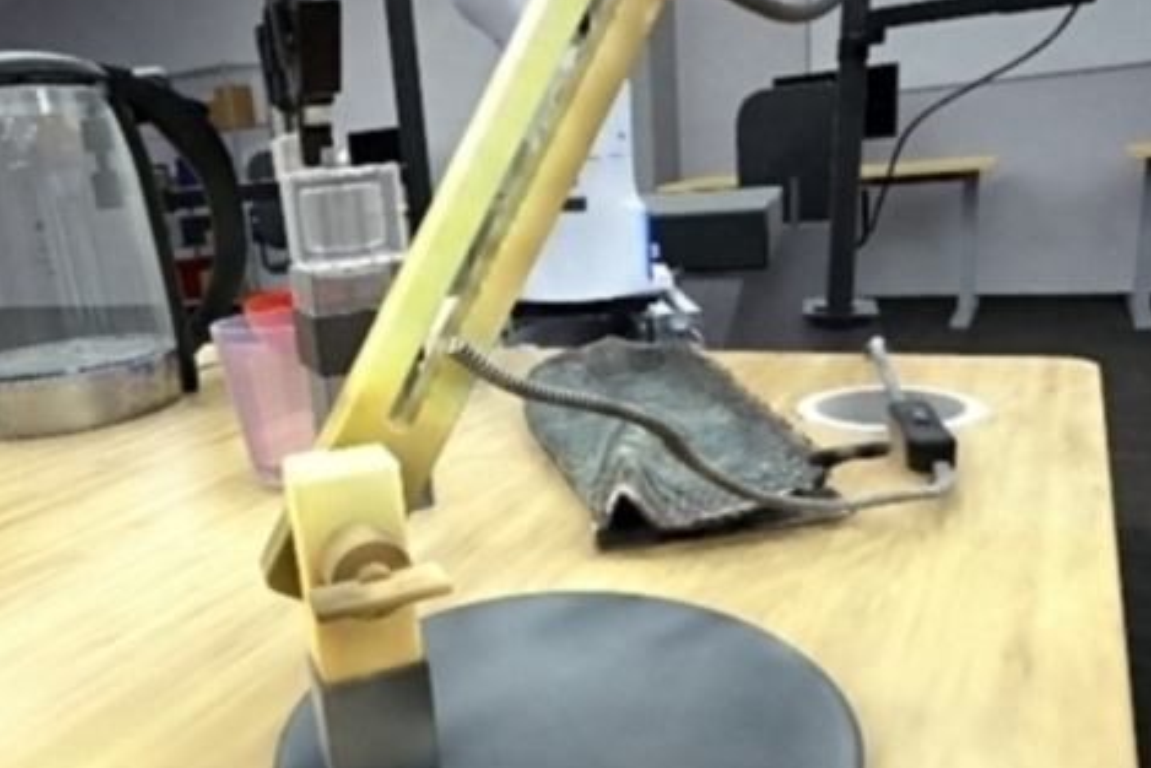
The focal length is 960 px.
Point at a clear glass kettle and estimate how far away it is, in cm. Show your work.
Location: (79, 244)
Opposite edges: (33, 51), (130, 421)
Span in the image = sqrt((130 - 33)^2 + (421 - 51)^2) = 383 px
Real span ≈ 24.4 cm
Distance = focal length * real span / span in the image = 960 * 24.4 / 383 = 61.2 cm
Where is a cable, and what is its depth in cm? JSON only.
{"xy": [914, 423], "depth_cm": 43.2}
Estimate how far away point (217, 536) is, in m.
0.43
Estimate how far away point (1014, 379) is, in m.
0.55
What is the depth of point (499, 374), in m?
0.23
